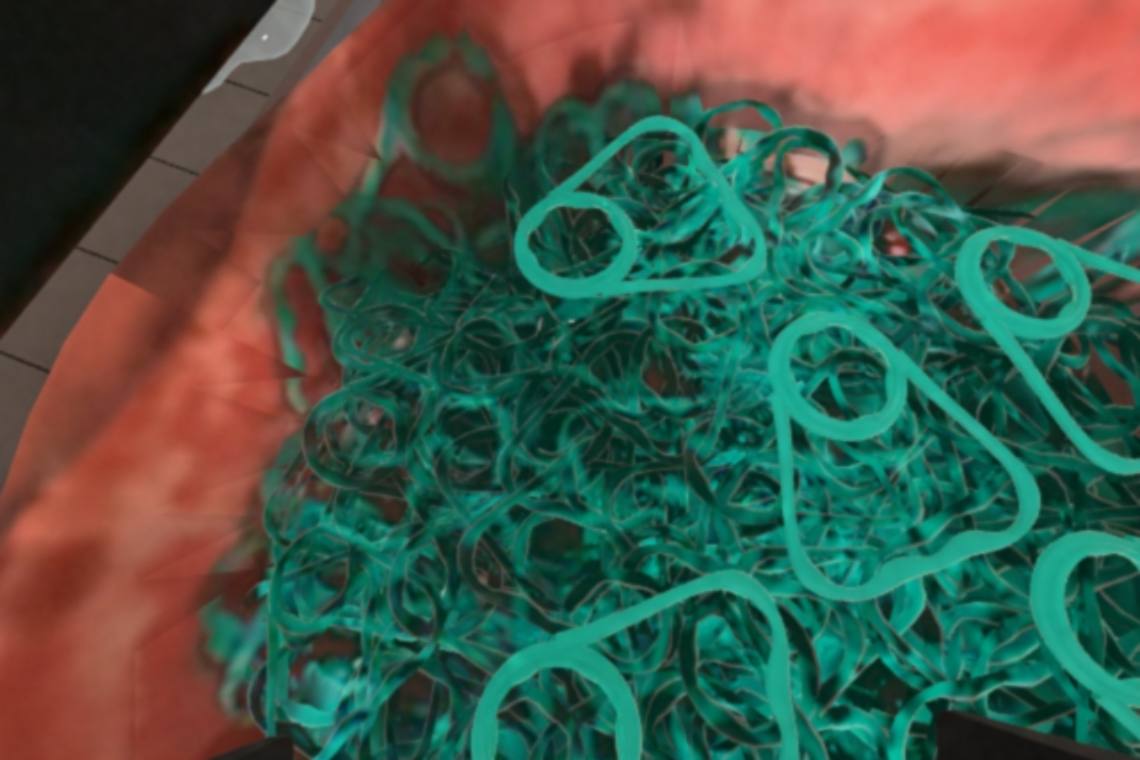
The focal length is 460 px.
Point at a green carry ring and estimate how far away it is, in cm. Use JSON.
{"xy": [779, 374], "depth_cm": 11.1}
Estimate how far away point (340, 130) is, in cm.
15.1
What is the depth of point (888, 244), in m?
0.161
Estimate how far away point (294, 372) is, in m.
0.179
